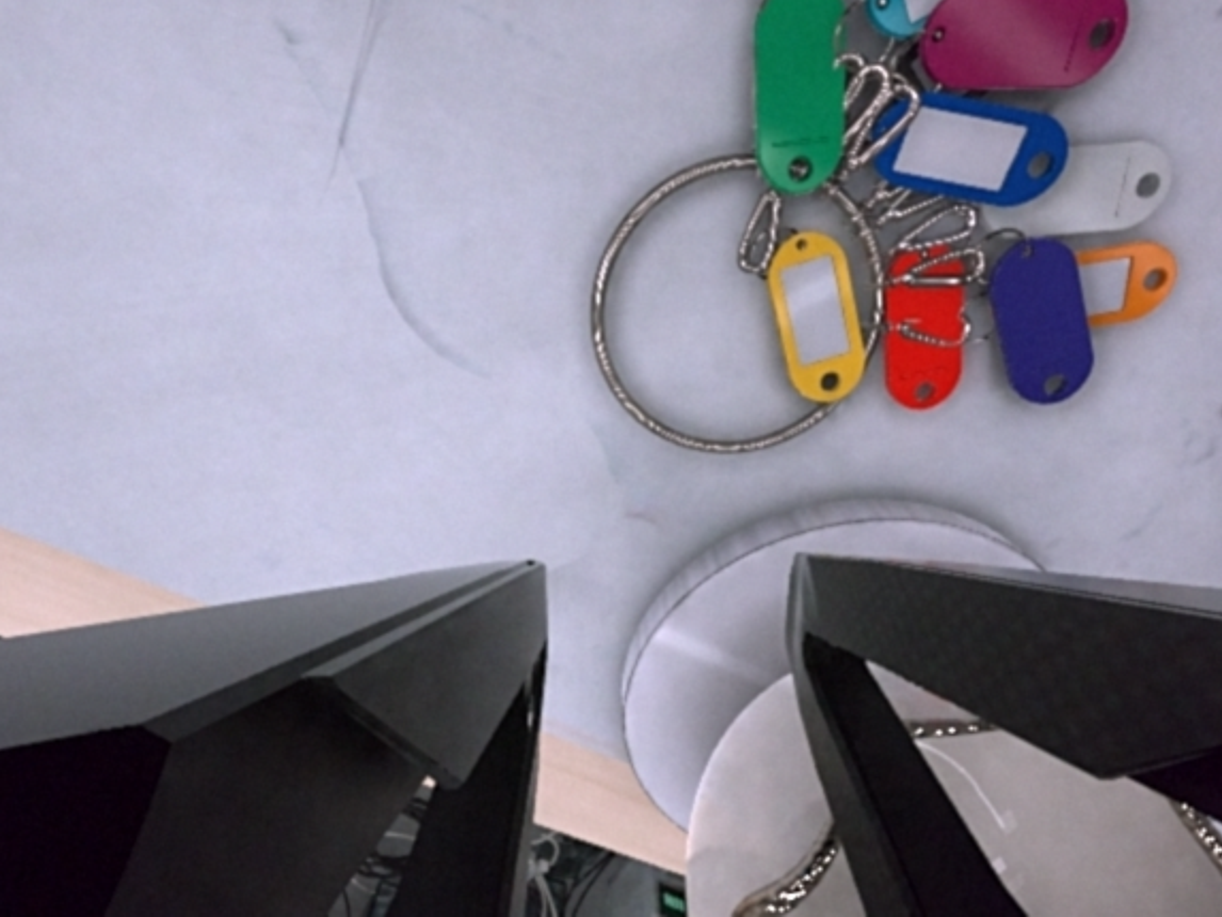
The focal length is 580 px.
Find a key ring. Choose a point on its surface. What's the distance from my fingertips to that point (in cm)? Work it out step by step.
Where the fingertips would meet: pixel (670, 617), depth ≈ 7.6 cm
Key ring: pixel (990, 154), depth ≈ 15.0 cm
Forward = object depth − fingertip depth = 15.0 − 7.6 = 7.4 cm
Right of the fingertips ≈ 9.2 cm
Down from the fingertips ≈ -9.9 cm
Distance = √(forward² + right² + down²) = √(7.4² + 9.2² + (-9.9)²) = 15.4 cm
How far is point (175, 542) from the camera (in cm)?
20.5
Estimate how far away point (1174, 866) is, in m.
0.16
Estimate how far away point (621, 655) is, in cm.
22.0
